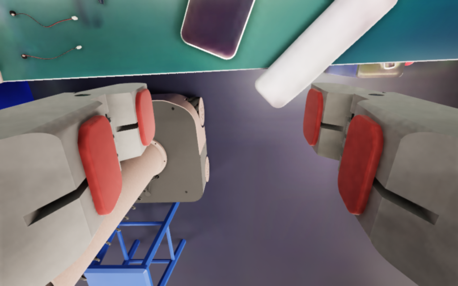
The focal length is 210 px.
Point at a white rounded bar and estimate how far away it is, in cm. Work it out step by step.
Location: (320, 46)
Opposite edges: (309, 26), (338, 57)
Apparent size = √((338 - 309)² + (57 - 26)²) = 42 px
Real size ≈ 5.5 cm
Depth = focal length × real size / apparent size = 210 × 5.5 / 42 = 27.5 cm
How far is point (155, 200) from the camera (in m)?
1.039
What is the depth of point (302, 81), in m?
0.292
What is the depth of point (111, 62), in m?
0.303
